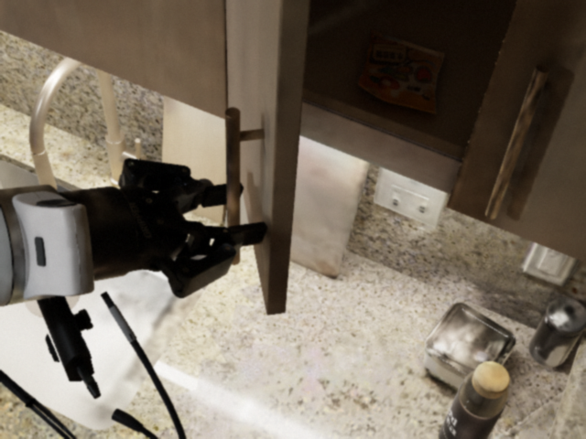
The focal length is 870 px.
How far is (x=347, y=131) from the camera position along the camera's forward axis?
96.6 centimetres

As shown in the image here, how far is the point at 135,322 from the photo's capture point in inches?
66.49

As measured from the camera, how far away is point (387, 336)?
1.525m

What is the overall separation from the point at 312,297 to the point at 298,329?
7.1 centimetres

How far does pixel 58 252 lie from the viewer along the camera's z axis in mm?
602

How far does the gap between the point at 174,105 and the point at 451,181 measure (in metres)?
0.700

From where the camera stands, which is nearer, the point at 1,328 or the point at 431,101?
the point at 431,101

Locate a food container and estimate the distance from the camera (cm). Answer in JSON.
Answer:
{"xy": [464, 336], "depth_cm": 144.9}

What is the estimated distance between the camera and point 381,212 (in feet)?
4.936

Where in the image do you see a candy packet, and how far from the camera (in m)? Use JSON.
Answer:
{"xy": [406, 69], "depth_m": 0.945}

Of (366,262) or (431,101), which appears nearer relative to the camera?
(431,101)

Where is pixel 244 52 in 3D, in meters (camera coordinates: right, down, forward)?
(-0.042, -0.147, 0.765)

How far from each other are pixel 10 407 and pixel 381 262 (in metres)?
0.694

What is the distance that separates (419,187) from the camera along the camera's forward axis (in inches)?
55.22

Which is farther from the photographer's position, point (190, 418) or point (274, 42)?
point (190, 418)

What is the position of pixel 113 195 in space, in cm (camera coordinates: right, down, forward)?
(-14.1, -1.9, 68.4)

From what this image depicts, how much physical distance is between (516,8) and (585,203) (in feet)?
0.747

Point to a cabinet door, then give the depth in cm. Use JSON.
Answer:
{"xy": [255, 119], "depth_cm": 75.3}

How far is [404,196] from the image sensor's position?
56.37 inches

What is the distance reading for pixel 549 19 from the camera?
0.723m
